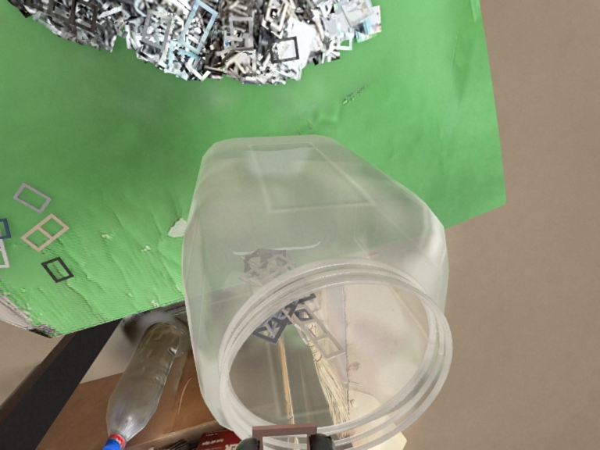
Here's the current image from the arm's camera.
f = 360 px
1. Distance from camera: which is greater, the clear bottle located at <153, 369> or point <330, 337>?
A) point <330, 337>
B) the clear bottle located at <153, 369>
B
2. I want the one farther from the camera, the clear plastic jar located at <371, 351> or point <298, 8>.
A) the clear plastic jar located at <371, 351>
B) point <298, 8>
B
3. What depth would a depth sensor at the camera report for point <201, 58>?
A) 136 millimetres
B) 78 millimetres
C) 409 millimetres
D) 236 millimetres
D
